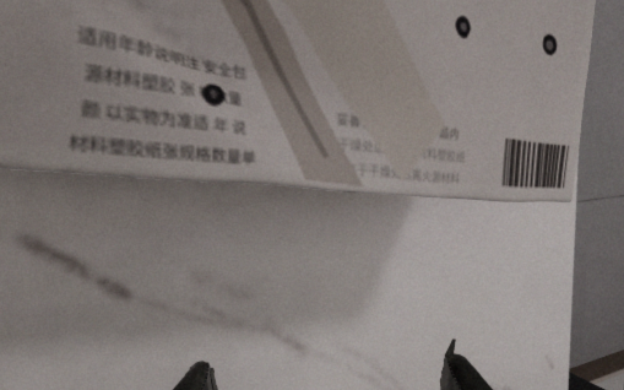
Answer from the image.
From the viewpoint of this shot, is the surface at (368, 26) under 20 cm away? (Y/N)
Y.
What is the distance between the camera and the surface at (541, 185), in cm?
Estimated at 11.1 cm.
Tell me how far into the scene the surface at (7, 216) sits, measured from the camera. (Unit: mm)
I'd say 129 mm.
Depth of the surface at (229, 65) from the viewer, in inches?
It's roughly 3.4 in from the lens.
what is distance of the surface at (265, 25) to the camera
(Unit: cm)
Roughly 8.6 cm.
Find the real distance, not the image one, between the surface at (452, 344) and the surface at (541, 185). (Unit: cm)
It comes to 4.8 cm.
